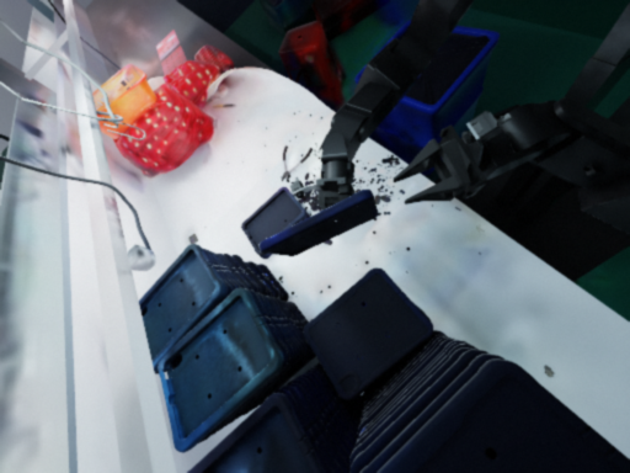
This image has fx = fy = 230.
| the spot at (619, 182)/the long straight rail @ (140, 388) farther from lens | The spot at (619, 182) |
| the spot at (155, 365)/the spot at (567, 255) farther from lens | The spot at (567, 255) |
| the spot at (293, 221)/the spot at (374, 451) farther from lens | The spot at (293, 221) |
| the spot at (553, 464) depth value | 0.18 m |
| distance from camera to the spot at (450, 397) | 0.23 m |
